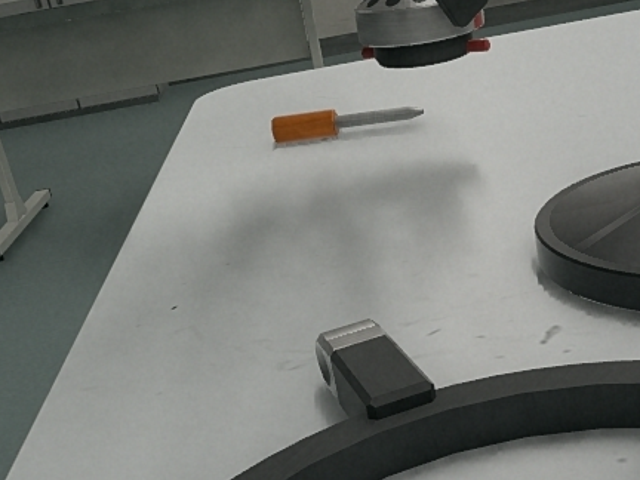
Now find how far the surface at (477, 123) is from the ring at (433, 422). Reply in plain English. The distance is about 35.4 cm.
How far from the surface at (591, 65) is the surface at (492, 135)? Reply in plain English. About 15.9 cm, straight-line.
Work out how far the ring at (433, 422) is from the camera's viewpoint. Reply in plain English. Close to 26.0 cm.
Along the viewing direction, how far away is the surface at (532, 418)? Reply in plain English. It's about 26.2 cm away.
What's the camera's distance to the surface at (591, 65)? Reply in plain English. Estimated at 67.4 cm.
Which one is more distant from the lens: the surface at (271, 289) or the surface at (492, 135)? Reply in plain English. It would be the surface at (492, 135).
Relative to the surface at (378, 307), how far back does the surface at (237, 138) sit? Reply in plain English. Estimated 29.9 cm.
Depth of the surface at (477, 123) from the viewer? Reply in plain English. Maybe 58.7 cm.
